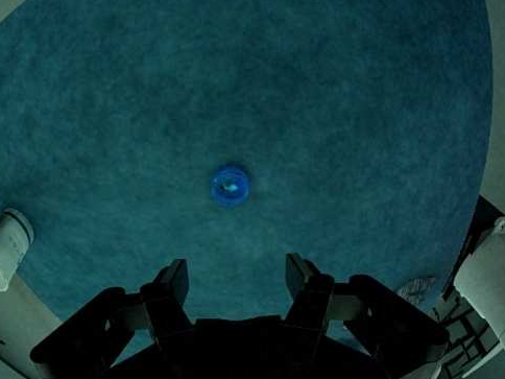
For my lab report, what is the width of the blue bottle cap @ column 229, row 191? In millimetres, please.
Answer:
31 mm, roughly.
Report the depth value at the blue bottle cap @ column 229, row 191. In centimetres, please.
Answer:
Looks like 21.1 cm.
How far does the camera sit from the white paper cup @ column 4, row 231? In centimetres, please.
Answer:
The camera is 19.0 cm from the white paper cup @ column 4, row 231.
